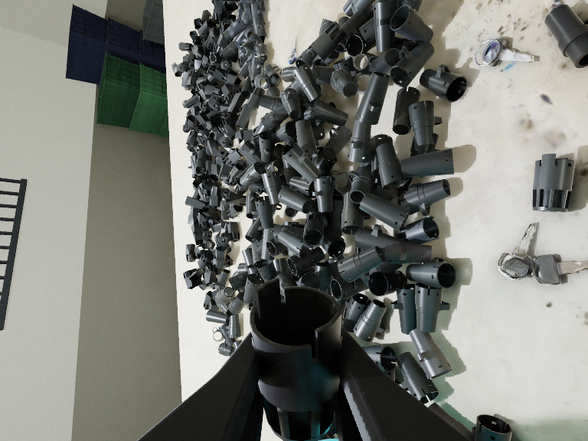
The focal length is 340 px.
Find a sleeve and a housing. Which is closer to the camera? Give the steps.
Sleeve: pixel (429, 270), depth ≈ 32.5 cm
Housing: pixel (292, 378), depth ≈ 8.4 cm
Depths: 8.4 < 32.5
Closer to the camera: housing
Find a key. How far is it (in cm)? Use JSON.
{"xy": [498, 47], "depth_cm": 31.2}
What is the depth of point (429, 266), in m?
0.327
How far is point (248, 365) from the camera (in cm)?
8.0
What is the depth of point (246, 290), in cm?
54.3
